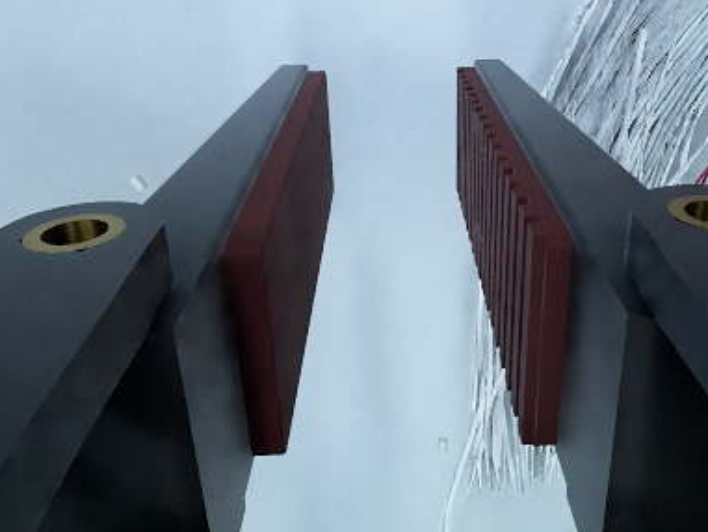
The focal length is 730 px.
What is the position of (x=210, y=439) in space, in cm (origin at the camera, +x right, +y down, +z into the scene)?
(-1.0, 1.2, 5.3)

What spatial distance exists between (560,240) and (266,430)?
3.0cm

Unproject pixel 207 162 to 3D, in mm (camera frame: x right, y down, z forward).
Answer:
(-15, -10, 75)

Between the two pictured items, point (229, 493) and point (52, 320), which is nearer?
point (52, 320)

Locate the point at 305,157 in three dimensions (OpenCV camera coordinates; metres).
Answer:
(-0.006, -0.013, 0.088)

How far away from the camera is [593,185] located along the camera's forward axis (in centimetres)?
6.4

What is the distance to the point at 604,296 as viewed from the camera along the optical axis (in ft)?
0.157

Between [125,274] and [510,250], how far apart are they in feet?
0.128

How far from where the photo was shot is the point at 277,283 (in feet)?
0.214

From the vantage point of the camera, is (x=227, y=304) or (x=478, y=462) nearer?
(x=227, y=304)

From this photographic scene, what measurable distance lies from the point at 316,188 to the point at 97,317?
0.065 meters

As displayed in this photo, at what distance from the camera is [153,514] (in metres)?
0.050

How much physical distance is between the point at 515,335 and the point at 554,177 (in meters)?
0.015

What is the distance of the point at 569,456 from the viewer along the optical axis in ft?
0.198

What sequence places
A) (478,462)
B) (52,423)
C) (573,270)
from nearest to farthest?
(52,423), (573,270), (478,462)

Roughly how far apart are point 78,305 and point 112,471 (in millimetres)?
15

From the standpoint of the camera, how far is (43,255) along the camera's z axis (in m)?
0.044

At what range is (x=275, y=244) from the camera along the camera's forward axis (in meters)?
0.065

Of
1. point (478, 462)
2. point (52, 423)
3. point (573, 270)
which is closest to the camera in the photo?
point (52, 423)

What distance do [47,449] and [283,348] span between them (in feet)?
0.120

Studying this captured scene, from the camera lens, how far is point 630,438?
47 millimetres

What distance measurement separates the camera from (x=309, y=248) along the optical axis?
0.089m

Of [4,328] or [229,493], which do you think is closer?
[4,328]
